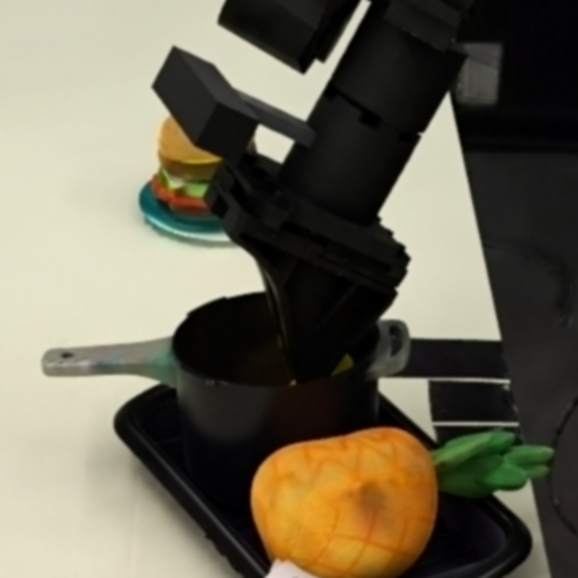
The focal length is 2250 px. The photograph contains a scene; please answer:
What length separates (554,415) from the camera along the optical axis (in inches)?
111.50

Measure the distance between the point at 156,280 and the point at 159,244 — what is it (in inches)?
2.05

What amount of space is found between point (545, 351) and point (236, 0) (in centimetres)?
188.2

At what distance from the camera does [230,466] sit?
120.4 cm

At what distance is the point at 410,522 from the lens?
3.688 feet

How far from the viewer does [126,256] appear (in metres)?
1.49

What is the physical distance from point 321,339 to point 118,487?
146mm

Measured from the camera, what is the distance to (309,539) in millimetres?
1111

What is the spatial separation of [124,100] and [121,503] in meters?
0.55

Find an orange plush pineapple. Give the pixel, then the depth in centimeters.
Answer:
(379, 492), 111.5 centimeters

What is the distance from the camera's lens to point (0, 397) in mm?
1331

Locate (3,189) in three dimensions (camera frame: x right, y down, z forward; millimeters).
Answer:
(-198, -69, 1578)

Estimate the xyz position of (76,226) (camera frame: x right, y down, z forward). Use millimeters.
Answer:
(-144, -42, 1531)

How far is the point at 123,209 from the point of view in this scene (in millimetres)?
1556

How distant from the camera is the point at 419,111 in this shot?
3.767ft

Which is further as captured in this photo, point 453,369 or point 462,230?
point 462,230
